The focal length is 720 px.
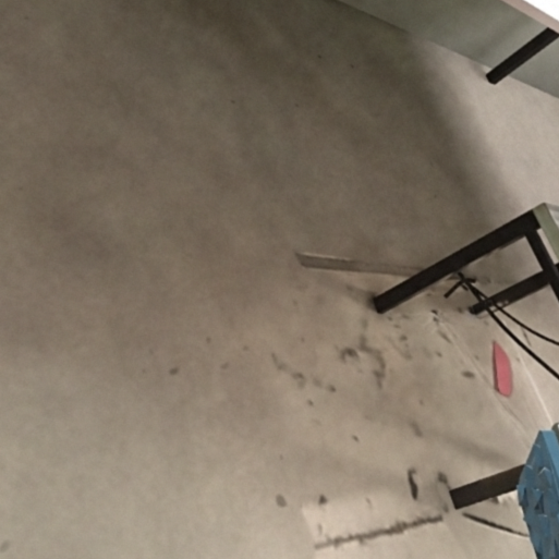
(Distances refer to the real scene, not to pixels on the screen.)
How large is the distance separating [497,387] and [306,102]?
0.78 m

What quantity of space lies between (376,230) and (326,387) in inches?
18.17

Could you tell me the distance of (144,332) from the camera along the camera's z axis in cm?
110.7

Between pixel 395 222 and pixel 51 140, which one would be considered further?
pixel 395 222

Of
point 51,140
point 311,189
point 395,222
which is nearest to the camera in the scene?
point 51,140

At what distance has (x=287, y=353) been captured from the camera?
1.28 meters

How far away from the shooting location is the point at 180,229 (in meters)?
1.25

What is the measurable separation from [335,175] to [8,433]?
947mm

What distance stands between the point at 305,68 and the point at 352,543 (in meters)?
1.10

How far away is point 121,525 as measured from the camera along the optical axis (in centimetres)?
96.3

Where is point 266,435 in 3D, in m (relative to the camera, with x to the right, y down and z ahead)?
(-0.021, 0.239, 1.176)

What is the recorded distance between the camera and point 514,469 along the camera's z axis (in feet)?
4.27

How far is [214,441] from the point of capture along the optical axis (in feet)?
3.63

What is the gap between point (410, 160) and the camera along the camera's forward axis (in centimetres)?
188.4

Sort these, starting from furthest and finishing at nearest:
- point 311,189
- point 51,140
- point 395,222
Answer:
1. point 395,222
2. point 311,189
3. point 51,140

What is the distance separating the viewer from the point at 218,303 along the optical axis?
1.23 m

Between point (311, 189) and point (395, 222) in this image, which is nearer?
point (311, 189)

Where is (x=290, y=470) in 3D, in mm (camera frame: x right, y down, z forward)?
(16, 291, 1178)

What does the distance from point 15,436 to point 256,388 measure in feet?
1.33

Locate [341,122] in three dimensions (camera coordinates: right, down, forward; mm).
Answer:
(155, -391, 1751)

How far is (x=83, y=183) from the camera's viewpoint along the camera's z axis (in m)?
1.15

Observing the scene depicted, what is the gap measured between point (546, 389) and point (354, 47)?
1030 millimetres
